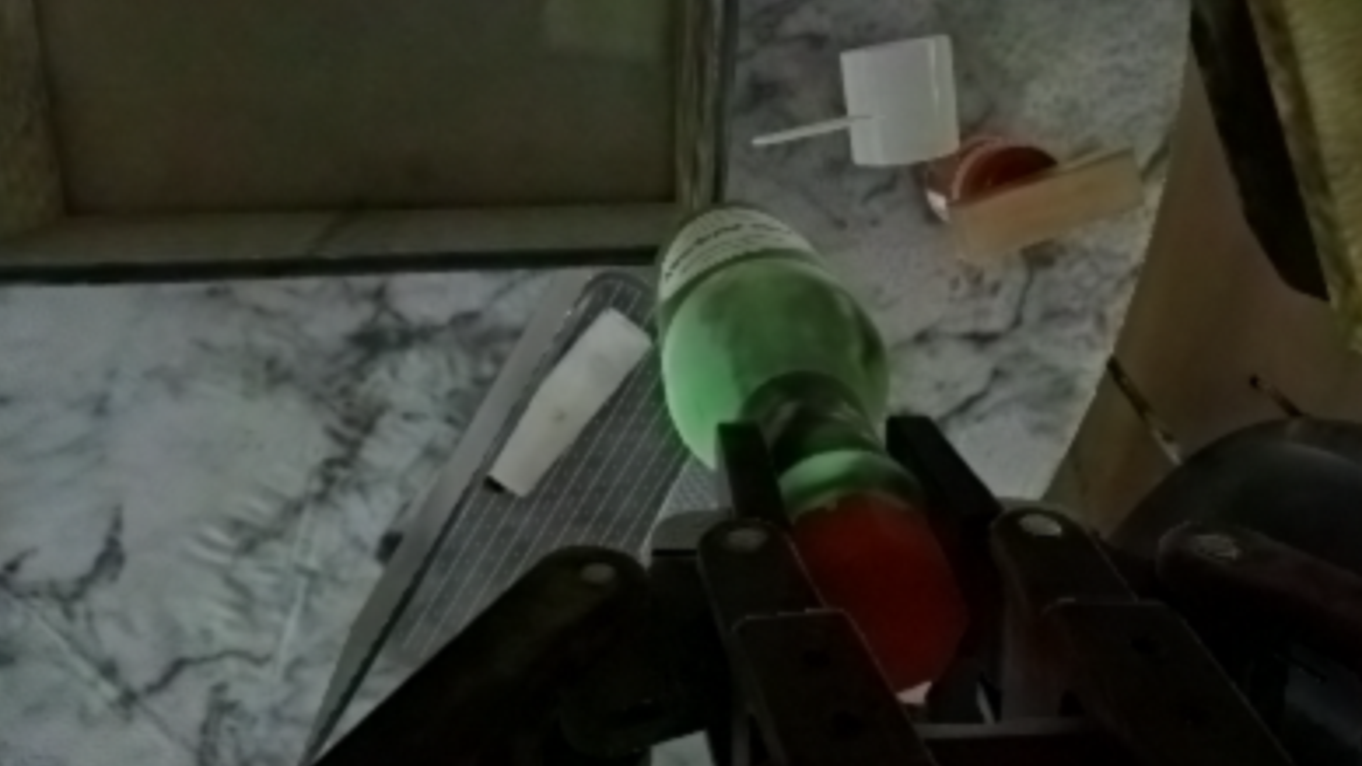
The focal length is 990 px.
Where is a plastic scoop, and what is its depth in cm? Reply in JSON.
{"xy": [898, 96], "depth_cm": 40.8}
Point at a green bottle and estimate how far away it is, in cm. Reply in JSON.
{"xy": [789, 348], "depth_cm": 19.0}
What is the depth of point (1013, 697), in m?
0.113
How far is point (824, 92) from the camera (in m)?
0.449
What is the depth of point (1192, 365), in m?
1.331
